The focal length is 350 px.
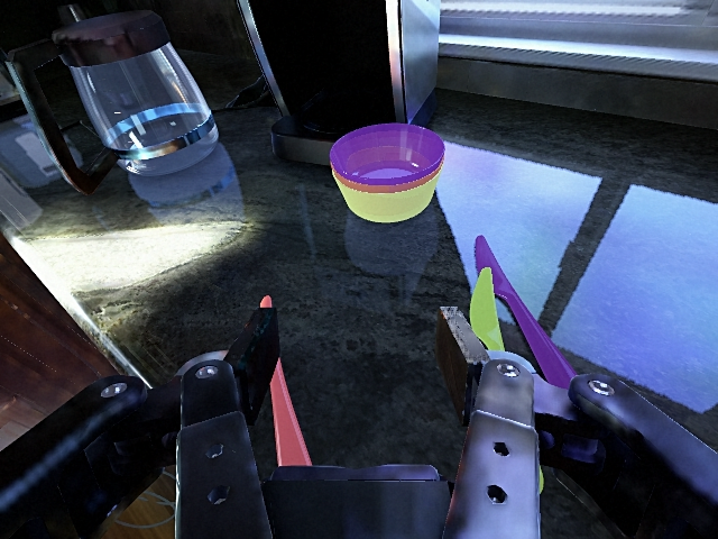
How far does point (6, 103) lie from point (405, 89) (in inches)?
38.31

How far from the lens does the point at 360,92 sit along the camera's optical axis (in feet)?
1.81

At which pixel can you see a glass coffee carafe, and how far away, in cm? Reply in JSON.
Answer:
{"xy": [129, 83], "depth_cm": 42.2}

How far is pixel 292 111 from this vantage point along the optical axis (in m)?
0.52

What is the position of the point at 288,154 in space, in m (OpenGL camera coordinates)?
(-0.099, 0.162, -0.485)

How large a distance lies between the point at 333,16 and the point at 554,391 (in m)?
0.58

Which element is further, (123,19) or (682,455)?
(123,19)

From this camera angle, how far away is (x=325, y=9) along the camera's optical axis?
503 mm

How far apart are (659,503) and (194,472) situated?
8.2 cm

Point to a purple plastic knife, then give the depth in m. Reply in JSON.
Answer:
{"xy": [548, 364], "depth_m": 0.241}

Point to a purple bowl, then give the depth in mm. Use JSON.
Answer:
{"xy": [367, 153], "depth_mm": 413}

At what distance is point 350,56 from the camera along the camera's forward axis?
21.09 inches

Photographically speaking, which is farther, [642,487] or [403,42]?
[403,42]

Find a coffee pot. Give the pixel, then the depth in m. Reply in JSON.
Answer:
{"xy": [112, 27], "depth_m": 0.392}

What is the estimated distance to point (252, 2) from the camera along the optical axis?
40.3 cm

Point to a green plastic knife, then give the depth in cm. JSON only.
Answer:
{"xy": [482, 313], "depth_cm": 27.6}

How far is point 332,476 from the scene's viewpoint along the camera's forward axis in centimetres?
6.2

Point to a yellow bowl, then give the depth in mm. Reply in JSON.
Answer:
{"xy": [386, 204], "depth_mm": 344}

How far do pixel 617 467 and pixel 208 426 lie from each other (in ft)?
0.31

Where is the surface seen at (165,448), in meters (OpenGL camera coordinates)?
(-0.046, -0.043, -0.082)

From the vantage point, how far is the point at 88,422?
0.229 feet

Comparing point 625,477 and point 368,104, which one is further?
point 368,104

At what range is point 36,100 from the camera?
393mm
